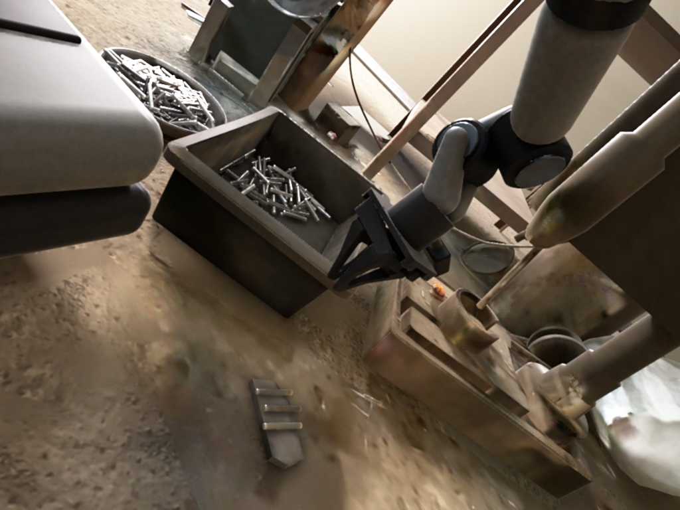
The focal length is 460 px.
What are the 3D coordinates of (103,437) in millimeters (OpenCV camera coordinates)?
(-219, 170, 423)

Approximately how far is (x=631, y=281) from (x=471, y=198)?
429mm

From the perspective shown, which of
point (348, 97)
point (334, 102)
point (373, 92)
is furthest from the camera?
point (373, 92)

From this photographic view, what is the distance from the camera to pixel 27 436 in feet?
1.27

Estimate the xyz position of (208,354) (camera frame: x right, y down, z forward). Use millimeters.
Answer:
(-161, 123, 561)

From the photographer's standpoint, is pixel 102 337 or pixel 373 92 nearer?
pixel 102 337

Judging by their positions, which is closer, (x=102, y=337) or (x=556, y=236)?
(x=102, y=337)

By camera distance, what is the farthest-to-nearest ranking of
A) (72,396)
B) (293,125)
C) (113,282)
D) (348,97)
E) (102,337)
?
(348,97) → (293,125) → (113,282) → (102,337) → (72,396)

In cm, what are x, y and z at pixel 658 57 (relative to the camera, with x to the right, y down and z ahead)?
(87.2, -54.1, 125.0)

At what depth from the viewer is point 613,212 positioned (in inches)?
27.84

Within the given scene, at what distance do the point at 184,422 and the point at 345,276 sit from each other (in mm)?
229

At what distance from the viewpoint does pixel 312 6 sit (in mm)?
1047

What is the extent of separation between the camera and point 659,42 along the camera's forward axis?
3.721 ft

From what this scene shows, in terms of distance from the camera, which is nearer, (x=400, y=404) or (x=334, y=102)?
(x=400, y=404)

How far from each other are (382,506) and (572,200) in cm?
48.9

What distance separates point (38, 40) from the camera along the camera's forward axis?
16.81 inches

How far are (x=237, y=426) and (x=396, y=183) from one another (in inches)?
43.67

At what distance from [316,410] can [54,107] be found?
0.45 meters

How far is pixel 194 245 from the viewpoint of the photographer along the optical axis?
670mm

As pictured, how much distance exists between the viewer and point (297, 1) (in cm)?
104.5

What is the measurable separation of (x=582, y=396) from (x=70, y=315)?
0.84 meters

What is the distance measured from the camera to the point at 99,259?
55.9cm

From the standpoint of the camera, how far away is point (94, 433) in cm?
42.1
